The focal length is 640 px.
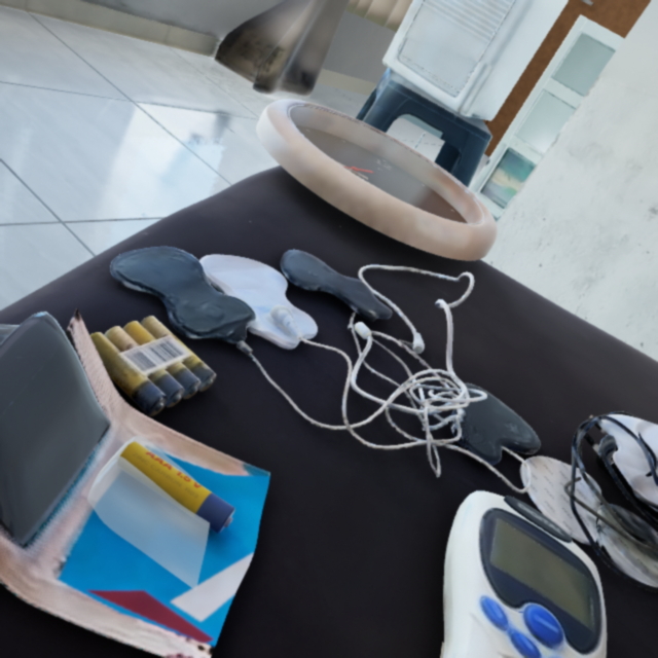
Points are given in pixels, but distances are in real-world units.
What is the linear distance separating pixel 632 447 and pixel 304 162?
1.015 feet

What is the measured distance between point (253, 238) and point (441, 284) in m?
0.175

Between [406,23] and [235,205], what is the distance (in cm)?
127.0

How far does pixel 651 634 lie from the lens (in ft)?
0.960

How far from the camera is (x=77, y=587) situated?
0.183 m

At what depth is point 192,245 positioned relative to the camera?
385mm

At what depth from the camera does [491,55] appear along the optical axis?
56.77 inches

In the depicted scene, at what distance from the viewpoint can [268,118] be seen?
545 millimetres

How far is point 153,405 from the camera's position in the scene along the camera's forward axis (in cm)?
24.8

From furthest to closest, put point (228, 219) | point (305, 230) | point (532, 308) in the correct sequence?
point (532, 308)
point (305, 230)
point (228, 219)

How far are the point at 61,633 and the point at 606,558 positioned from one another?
247mm

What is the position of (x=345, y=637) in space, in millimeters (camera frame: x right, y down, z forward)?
(6, 104, 216)

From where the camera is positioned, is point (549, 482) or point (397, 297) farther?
point (397, 297)

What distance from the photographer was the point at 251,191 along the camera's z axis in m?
0.505

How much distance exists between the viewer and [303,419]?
11.77 inches

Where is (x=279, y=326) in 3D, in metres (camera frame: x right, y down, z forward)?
(-0.027, -0.001, 0.348)

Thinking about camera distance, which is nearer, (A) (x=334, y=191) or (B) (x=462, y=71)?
(A) (x=334, y=191)

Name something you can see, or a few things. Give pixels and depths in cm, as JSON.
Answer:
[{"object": "battery packaging", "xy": [150, 509], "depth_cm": 21.0}, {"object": "wall clock", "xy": [324, 145], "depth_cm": 53.9}, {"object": "black electrical accessory", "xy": [608, 442], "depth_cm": 36.3}]
